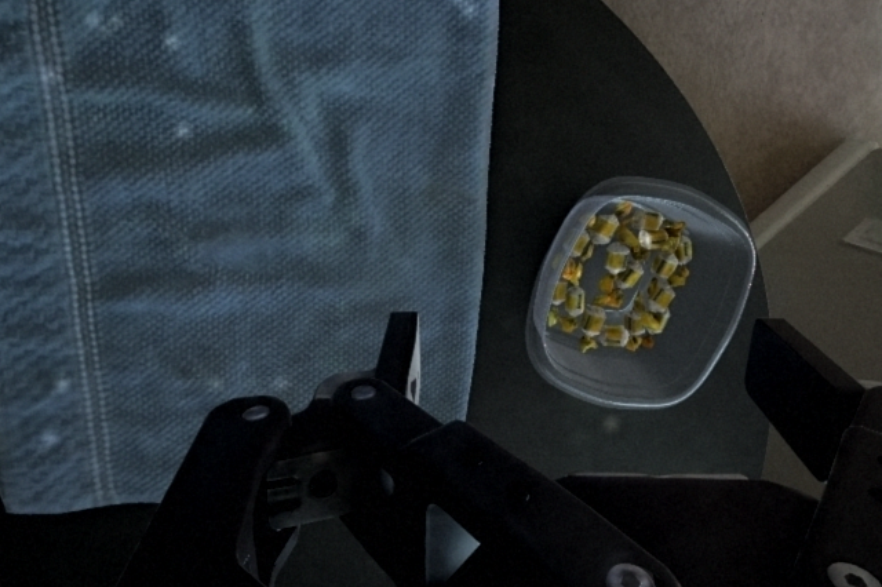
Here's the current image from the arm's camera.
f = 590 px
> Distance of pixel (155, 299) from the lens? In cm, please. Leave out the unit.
39.6
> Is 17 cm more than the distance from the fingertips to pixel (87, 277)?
no
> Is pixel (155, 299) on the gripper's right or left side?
left
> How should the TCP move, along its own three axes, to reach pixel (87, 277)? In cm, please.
left 27.7, down 6.6, forward 20.9
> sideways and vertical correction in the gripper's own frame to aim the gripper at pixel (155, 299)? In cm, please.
left 23.8, down 8.4
